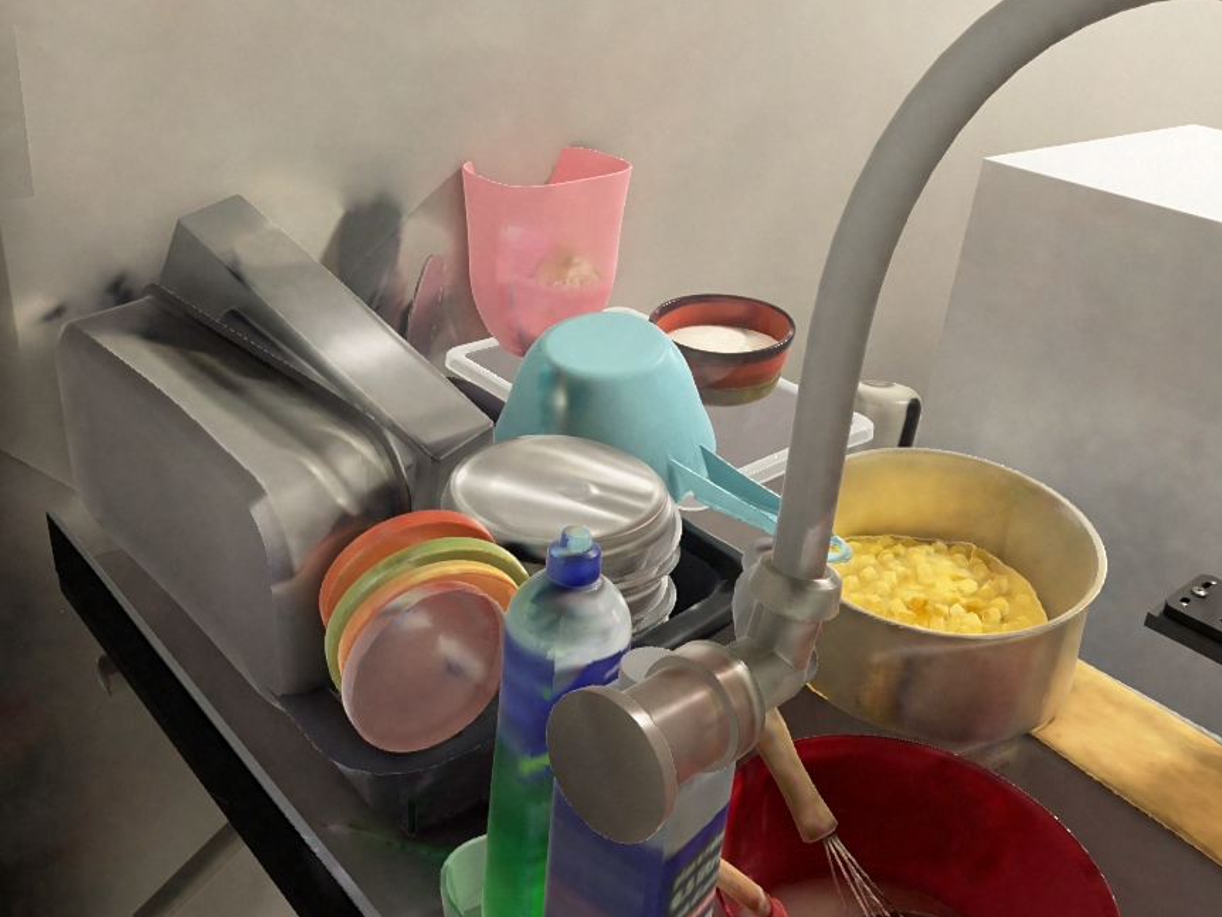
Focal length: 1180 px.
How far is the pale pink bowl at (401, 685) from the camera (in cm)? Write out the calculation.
Physical size ≈ 9.0 cm
Edges: (358, 732), (493, 598)
Size in the image = √((493 − 358)² + (732 − 598)²) = 190 px
Depth = focal length × physical size / size in the image = 1180 × 9.0 / 190 = 55.9 cm
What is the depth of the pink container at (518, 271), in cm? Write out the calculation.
Physical size ≈ 12.7 cm
Edges: (469, 257), (617, 246)
Size in the image = √((617 − 469)² + (257 − 246)²) = 148 px
Depth = focal length × physical size / size in the image = 1180 × 12.7 / 148 = 101.3 cm
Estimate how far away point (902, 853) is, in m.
0.737
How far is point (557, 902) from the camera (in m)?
0.491
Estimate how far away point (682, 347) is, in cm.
91.1
